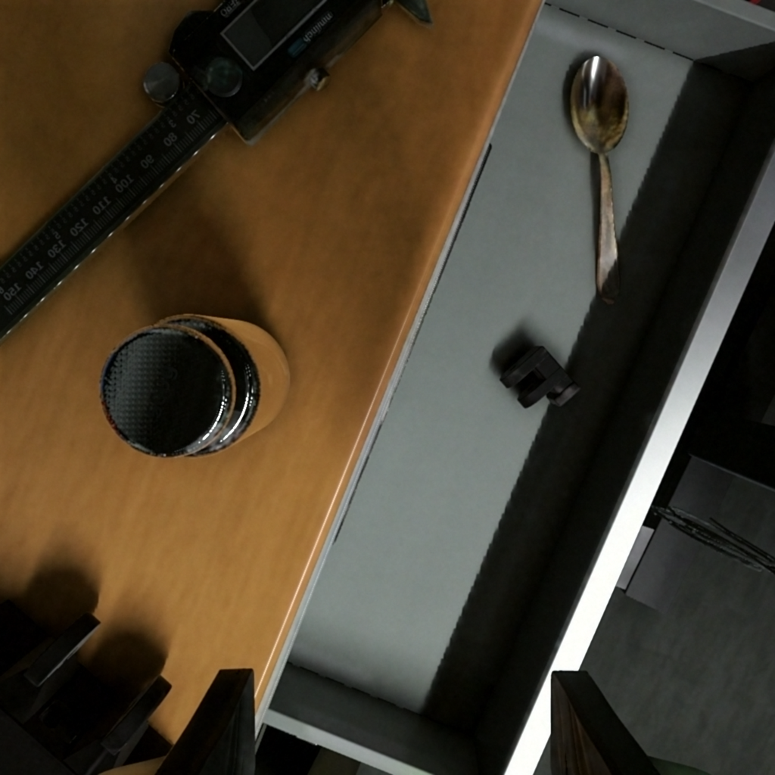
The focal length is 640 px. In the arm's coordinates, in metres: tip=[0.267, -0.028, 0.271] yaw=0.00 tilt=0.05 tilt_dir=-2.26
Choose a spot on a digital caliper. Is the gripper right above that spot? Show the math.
Digital caliper: pixel (238, 82)
Going straight down, the gripper lands at: (407, 447)
Error right in the image ~ -0.049 m
Error up in the image ~ 0.150 m
Image right, in the arm's axes = (cos(yaw), sin(yaw)) = (cos(0.00), sin(0.00)) = (1.000, 0.000)
Image up, in the arm's axes = (-sin(yaw), cos(yaw)) = (0.000, 1.000)
Move = error right * image right + error up * image up = -0.049 * (1.000, 0.000) + 0.150 * (0.000, 1.000) = (-0.049, 0.150) m
New position = tip + move = (0.267, -0.028) + (-0.049, 0.150) = (0.218, 0.122) m
Distance to move = sqrt((-0.049)**2 + 0.150**2) = 0.158 m
Lined up (within 0.02 m)? 0.158 >= 0.02, so no
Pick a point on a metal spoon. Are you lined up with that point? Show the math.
Metal spoon: pixel (602, 123)
Going straight down, the gripper lands at: (407, 447)
Error right in the image ~ 0.131 m
Error up in the image ~ 0.221 m
Image right, in the arm's axes = (cos(yaw), sin(yaw)) = (cos(0.00), sin(0.00)) = (1.000, 0.000)
Image up, in the arm's axes = (-sin(yaw), cos(yaw)) = (0.000, 1.000)
Move = error right * image right + error up * image up = 0.131 * (1.000, 0.000) + 0.221 * (0.000, 1.000) = (0.131, 0.221) m
New position = tip + move = (0.267, -0.028) + (0.131, 0.221) = (0.398, 0.193) m
Distance to move = sqrt(0.131**2 + 0.221**2) = 0.257 m
Lined up (within 0.02 m)? 0.257 >= 0.02, so no
